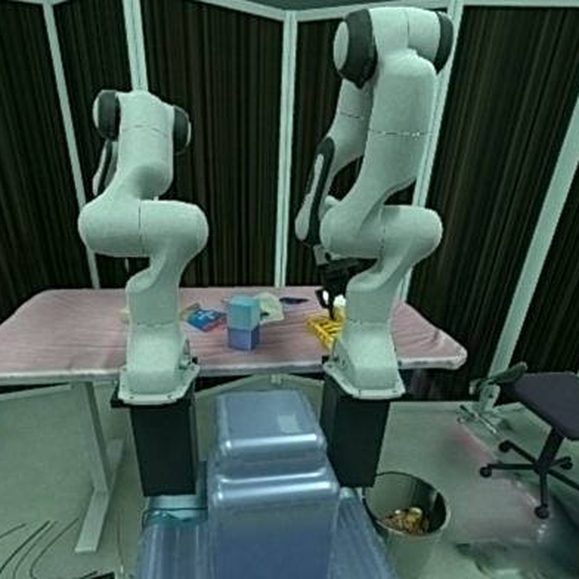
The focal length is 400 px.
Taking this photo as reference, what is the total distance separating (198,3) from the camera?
1.670m

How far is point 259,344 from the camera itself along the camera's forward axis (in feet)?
3.759

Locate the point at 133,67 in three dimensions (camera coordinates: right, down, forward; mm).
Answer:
(-562, -763, 1569)

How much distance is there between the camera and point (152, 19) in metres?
1.586

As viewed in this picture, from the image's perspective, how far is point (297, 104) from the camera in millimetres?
1964

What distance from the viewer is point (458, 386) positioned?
2.118 m

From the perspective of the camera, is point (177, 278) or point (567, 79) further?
point (567, 79)

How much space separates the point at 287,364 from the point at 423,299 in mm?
1158

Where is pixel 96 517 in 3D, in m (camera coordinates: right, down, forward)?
(-0.704, 0.832, 1.277)

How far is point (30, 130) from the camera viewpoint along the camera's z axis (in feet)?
5.838

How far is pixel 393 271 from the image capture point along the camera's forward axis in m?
0.888

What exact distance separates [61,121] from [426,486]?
2.066 m

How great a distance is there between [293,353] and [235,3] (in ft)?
4.639

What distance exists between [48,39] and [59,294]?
1.025 meters

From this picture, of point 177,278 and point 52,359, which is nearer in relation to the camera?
point 177,278

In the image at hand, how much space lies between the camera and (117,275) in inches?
75.85

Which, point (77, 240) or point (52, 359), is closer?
point (52, 359)
